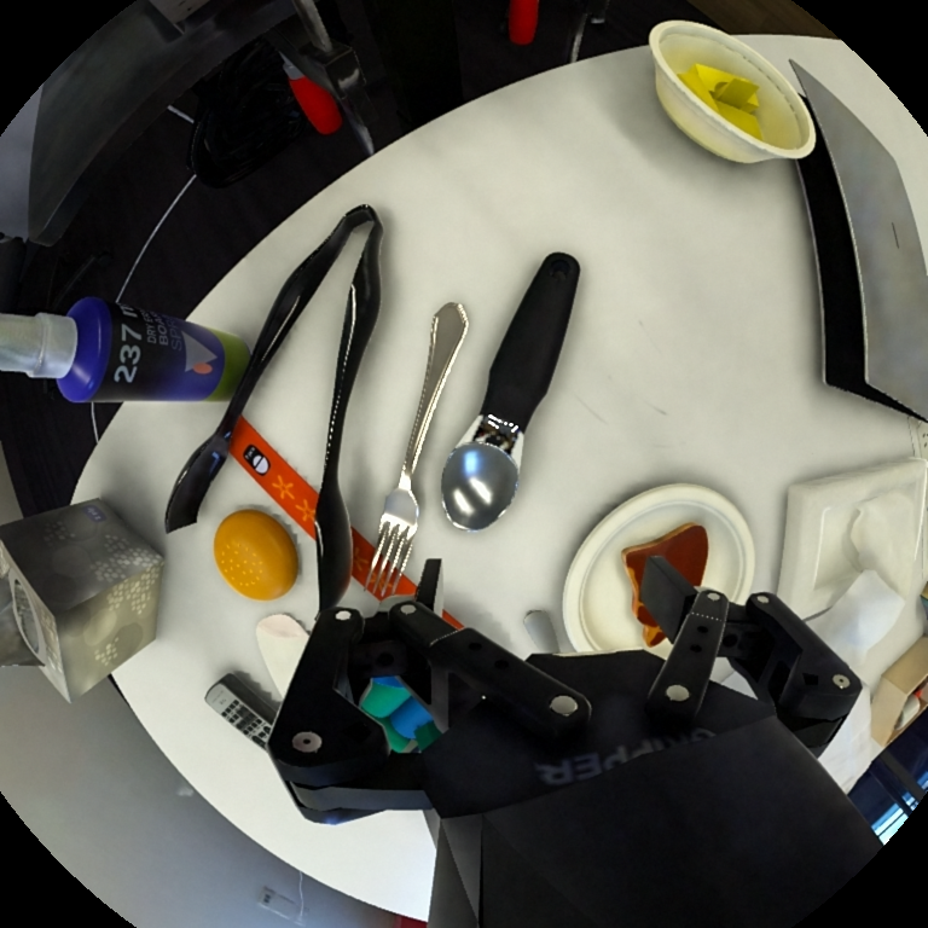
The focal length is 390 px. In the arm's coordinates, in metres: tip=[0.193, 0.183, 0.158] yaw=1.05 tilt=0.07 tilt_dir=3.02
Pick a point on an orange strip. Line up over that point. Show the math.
Orange strip: pixel (249, 447)
Spot straight below the gripper: (524, 517)
Gap right in the image ≈ -0.191 m
Gap up in the image ≈ 0.042 m
Image right, in the arm's axes = (cos(yaw), sin(yaw)) = (cos(1.05), sin(1.05)) = (0.498, 0.867)
Image up, in the arm's axes = (-sin(yaw), cos(yaw)) = (-0.867, 0.498)
Move = gap right × image right + gap up × image up = -0.191 × (0.498, 0.867) + 0.042 × (-0.867, 0.498) = (-0.132, -0.145) m
New position = tip + move = (0.193, 0.183) + (-0.132, -0.145) = (0.061, 0.038) m
Distance to move = √((-0.132)² + (-0.145)²) = 0.196 m
Lined up before moving (within 0.02 m)? 0.196 ≥ 0.02, so no
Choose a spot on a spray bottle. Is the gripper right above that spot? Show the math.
Spray bottle: pixel (195, 371)
Spot straight below the gripper: (524, 517)
Gap right in the image ≈ -0.191 m
Gap up in the image ≈ 0.092 m
Image right, in the arm's axes = (cos(yaw), sin(yaw)) = (cos(1.05), sin(1.05)) = (0.498, 0.867)
Image up, in the arm's axes = (-sin(yaw), cos(yaw)) = (-0.867, 0.498)
Move = gap right × image right + gap up × image up = -0.191 × (0.498, 0.867) + 0.092 × (-0.867, 0.498) = (-0.175, -0.120) m
New position = tip + move = (0.193, 0.183) + (-0.175, -0.120) = (0.018, 0.063) m
Distance to move = √((-0.175)² + (-0.120)²) = 0.212 m
Lined up (within 0.02 m)? 0.212 ≥ 0.02, so no
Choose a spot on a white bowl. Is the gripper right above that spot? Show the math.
White bowl: pixel (678, 106)
Spot straight below the gripper: (524, 517)
Gap right in the image ≈ 0.116 m
Gap up in the image ≈ 0.308 m
Image right, in the arm's axes = (cos(yaw), sin(yaw)) = (cos(1.05), sin(1.05)) = (0.498, 0.867)
Image up, in the arm's axes = (-sin(yaw), cos(yaw)) = (-0.867, 0.498)
Move = gap right × image right + gap up × image up = 0.116 × (0.498, 0.867) + 0.308 × (-0.867, 0.498) = (-0.209, 0.254) m
New position = tip + move = (0.193, 0.183) + (-0.209, 0.254) = (-0.016, 0.437) m
Distance to move = √((-0.209)² + 0.254²) = 0.329 m
Lined up (within 0.02 m)? 0.329 ≥ 0.02, so no
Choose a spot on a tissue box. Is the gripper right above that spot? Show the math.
Tissue box: pixel (99, 575)
Spot straight below the gripper: (524, 517)
Gap right in the image ≈ -0.319 m
Gap up in the image ≈ -0.051 m
Image right, in the arm's axes = (cos(yaw), sin(yaw)) = (cos(1.05), sin(1.05)) = (0.498, 0.867)
Image up, in the arm's axes = (-sin(yaw), cos(yaw)) = (-0.867, 0.498)
Move = gap right × image right + gap up × image up = -0.319 × (0.498, 0.867) + (-0.051) × (-0.867, 0.498) = (-0.115, -0.302) m
New position = tip + move = (0.193, 0.183) + (-0.115, -0.302) = (0.078, -0.119) m
Distance to move = √((-0.115)² + (-0.302)²) = 0.323 m
Lined up (within 0.02 m)? 0.323 ≥ 0.02, so no
